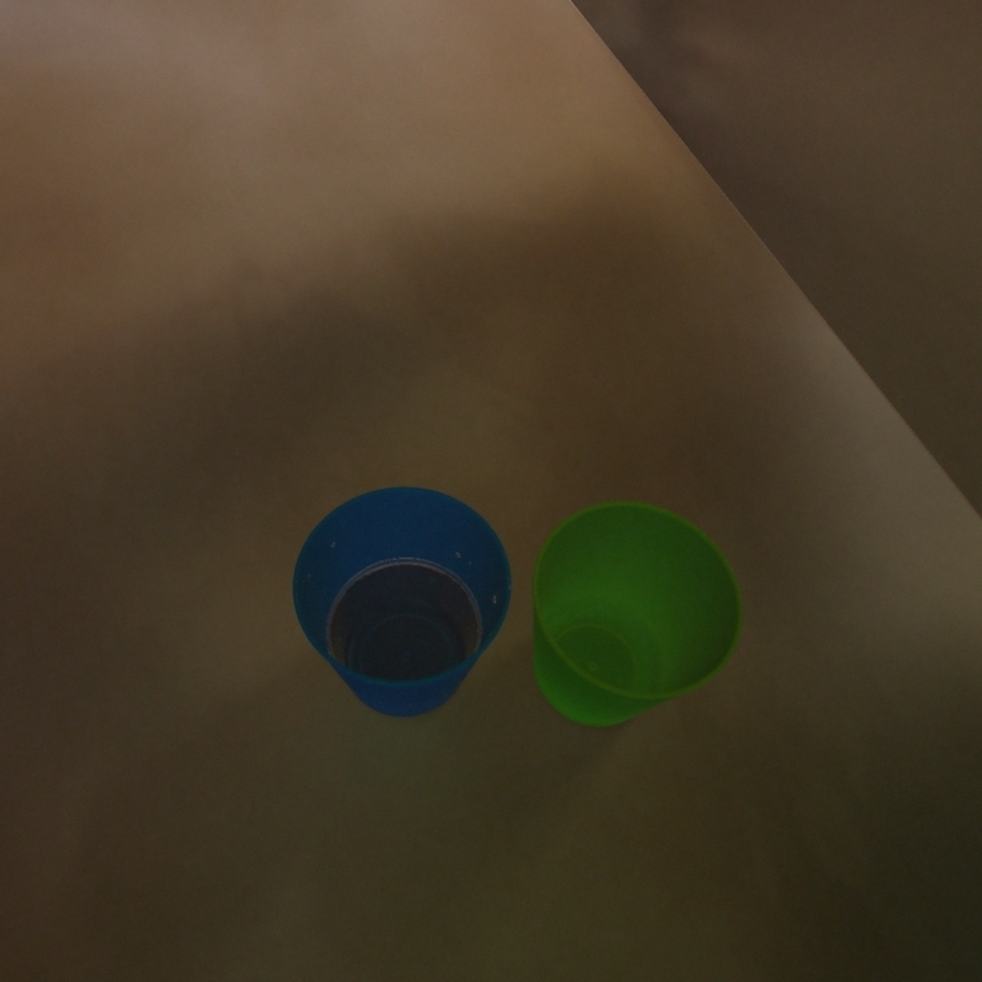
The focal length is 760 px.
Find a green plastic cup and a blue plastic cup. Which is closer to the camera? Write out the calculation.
Green plastic cup: pixel (631, 637), depth ≈ 34.6 cm
Blue plastic cup: pixel (431, 584), depth ≈ 31.4 cm
Comparison: 31.4 < 34.6
Answer: blue plastic cup
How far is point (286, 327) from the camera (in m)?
0.426
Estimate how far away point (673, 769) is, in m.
0.318
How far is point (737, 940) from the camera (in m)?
0.287
